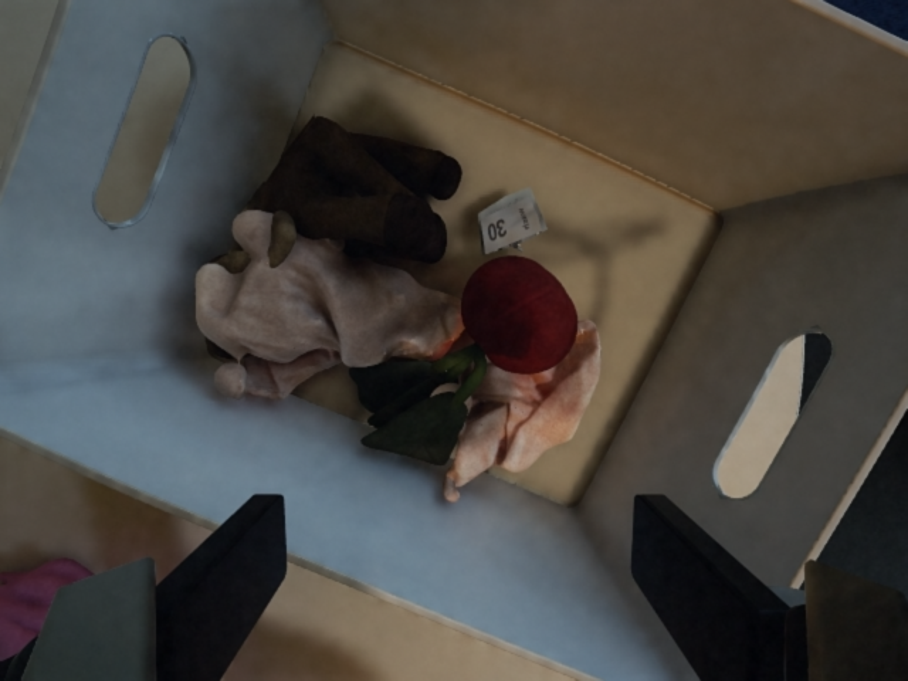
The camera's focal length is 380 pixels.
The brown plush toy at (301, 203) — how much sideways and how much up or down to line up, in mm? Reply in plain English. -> Aiming the tool tip at the brown plush toy without moving forward requires 96 mm to the left and 121 mm up.
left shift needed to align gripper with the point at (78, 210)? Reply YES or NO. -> YES
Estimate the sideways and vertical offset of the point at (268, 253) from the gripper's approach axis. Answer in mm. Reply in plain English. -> To center the point at (268, 253) on the tool axis, the gripper moves 114 mm to the left and 89 mm up.
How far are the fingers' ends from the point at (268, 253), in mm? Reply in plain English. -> Measured from the fingertips, the point at (268, 253) is 197 mm away.
